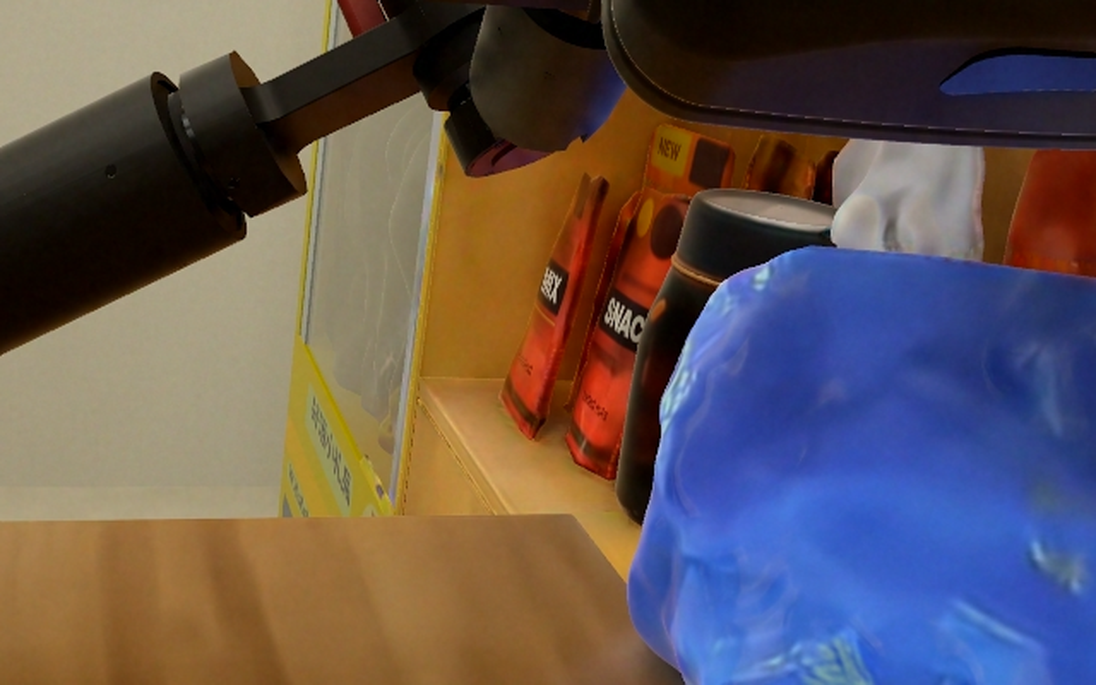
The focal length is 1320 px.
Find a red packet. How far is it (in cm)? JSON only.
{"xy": [542, 363], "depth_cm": 91.5}
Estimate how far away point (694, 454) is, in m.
0.492
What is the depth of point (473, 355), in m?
1.022
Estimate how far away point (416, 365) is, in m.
1.021
